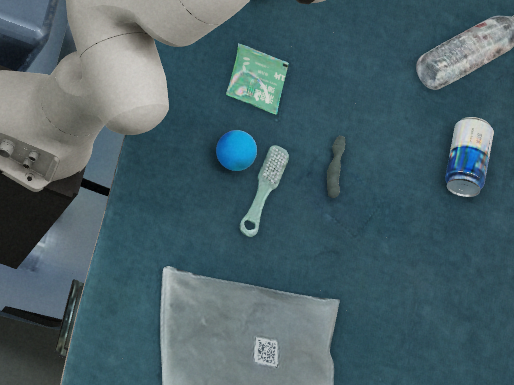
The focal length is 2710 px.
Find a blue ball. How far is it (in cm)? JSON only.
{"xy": [233, 149], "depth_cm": 423.2}
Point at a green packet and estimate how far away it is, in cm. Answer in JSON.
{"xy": [255, 66], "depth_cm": 437.0}
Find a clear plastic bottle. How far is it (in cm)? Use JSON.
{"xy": [447, 59], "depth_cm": 445.2}
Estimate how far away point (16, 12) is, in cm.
422.4
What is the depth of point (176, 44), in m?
3.794
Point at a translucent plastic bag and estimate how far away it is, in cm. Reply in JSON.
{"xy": [238, 349], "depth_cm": 412.9}
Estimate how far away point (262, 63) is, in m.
4.379
